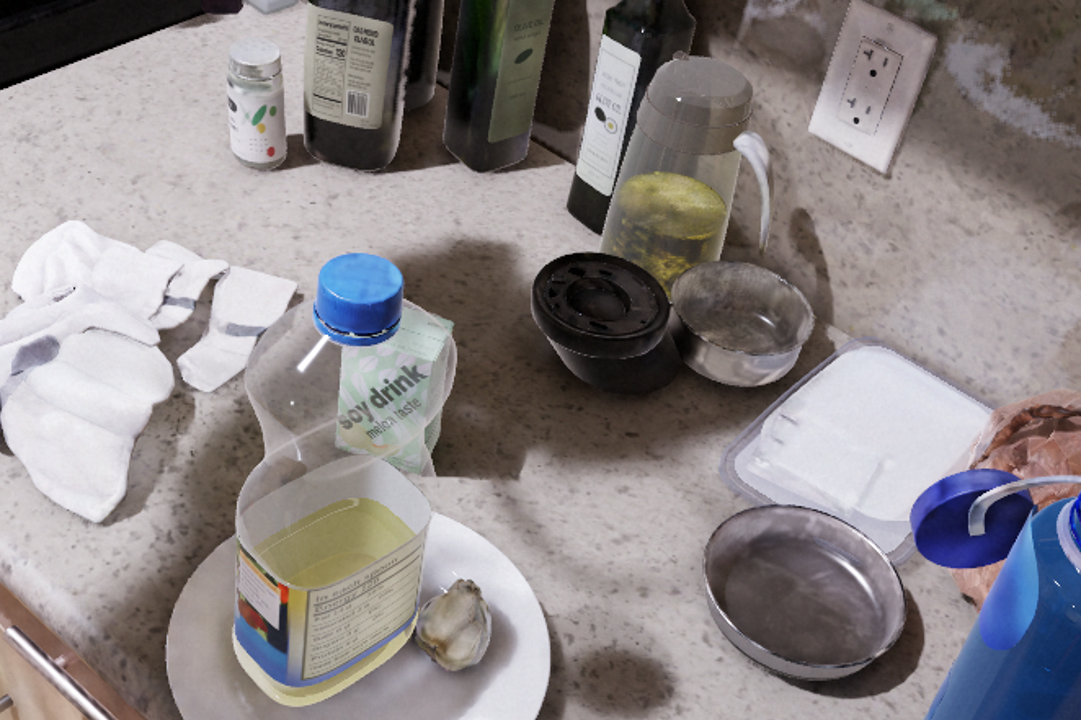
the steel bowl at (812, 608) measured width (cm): 12.8
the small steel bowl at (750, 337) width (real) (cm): 10.7
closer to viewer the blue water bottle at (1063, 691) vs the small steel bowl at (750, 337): blue water bottle
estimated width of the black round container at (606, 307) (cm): 9.5
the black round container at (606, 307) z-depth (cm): 107.3
